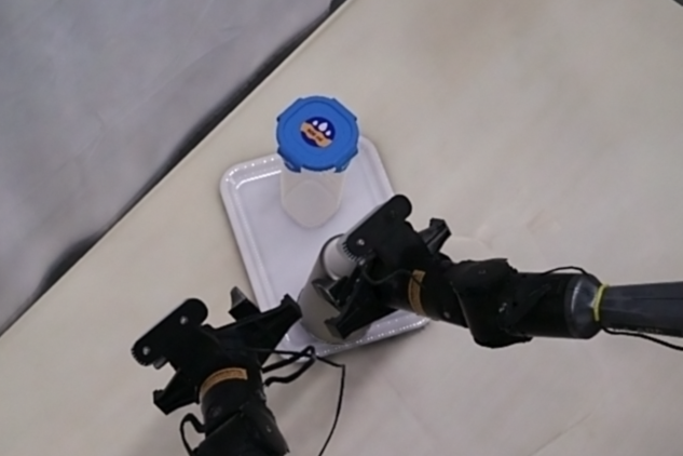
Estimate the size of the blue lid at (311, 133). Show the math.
Real size ≈ 8.7 cm
Edges: (276, 133), (359, 133)
Size in pixels = 359 − 276 = 83 px
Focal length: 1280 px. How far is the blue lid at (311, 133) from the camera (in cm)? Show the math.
Depth = focal length × real size ÷ size in pixels = 1280 × 8.7 ÷ 83 = 134.2 cm
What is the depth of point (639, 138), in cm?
155.5
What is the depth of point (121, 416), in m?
1.41
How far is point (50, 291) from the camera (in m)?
1.47
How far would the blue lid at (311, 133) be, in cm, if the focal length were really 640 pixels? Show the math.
Depth = focal length × real size ÷ size in pixels = 640 × 8.7 ÷ 83 = 67.1 cm
